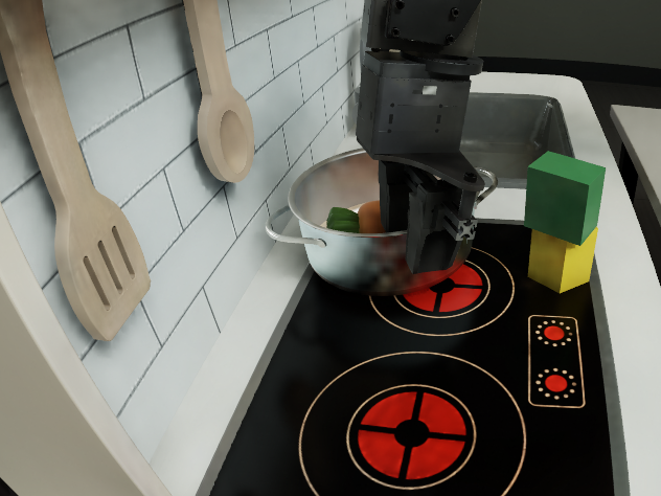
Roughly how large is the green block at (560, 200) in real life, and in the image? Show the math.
Real size ≈ 4.6 cm
Edge pixels: (551, 235), (573, 158)
Size in the image = √((573 − 551)² + (235 − 158)²) = 80 px
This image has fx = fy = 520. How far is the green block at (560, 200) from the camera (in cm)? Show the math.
Distance = focal length × real size ÷ size in the image = 520 × 4.6 ÷ 80 = 29.9 cm
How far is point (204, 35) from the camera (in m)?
0.222
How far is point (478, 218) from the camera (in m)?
0.386
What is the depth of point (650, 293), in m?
0.312
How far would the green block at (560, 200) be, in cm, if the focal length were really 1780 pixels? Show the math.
Distance = focal length × real size ÷ size in the image = 1780 × 4.6 ÷ 80 = 102.3 cm
